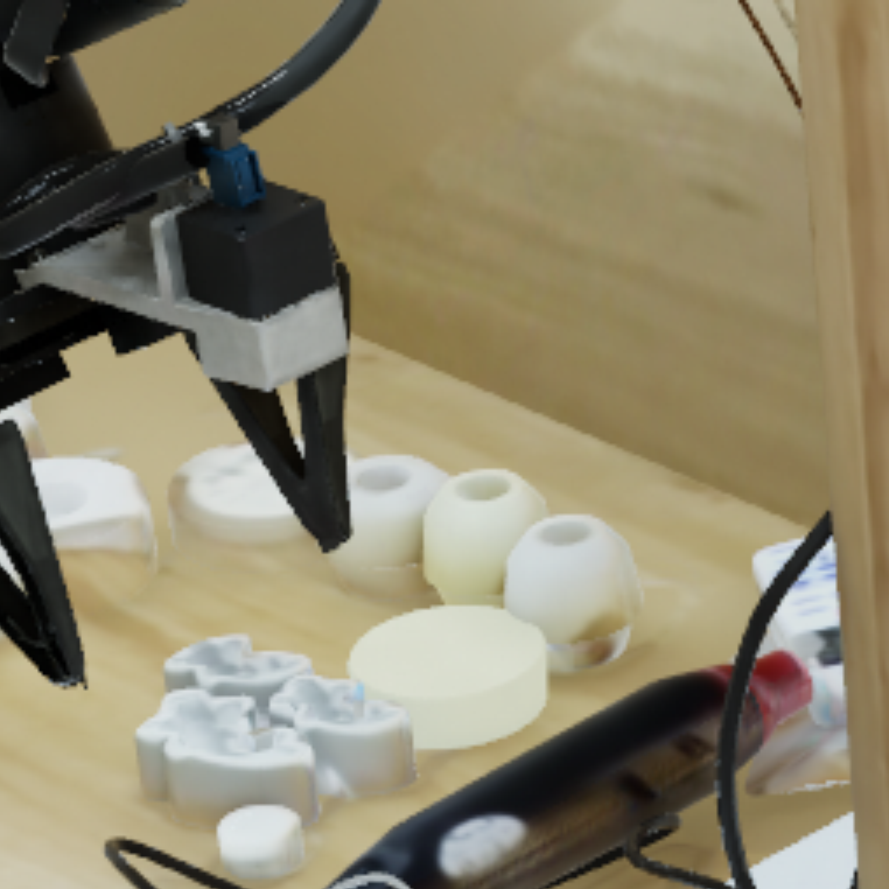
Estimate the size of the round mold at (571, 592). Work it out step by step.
Physical size ≈ 5.4 cm
Edge pixels: (550, 518), (593, 667)
Size in pixels = √((593 - 550)² + (667 - 518)²) = 155 px
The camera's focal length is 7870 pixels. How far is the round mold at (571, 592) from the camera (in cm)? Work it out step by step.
Distance = focal length · physical size / size in pixels = 7870 · 5.4 / 155 = 274.2 cm
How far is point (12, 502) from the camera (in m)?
2.095
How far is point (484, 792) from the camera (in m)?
2.596
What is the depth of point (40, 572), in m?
2.105
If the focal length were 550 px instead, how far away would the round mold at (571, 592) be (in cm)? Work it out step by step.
Distance = focal length · physical size / size in pixels = 550 · 5.4 / 155 = 19.2 cm
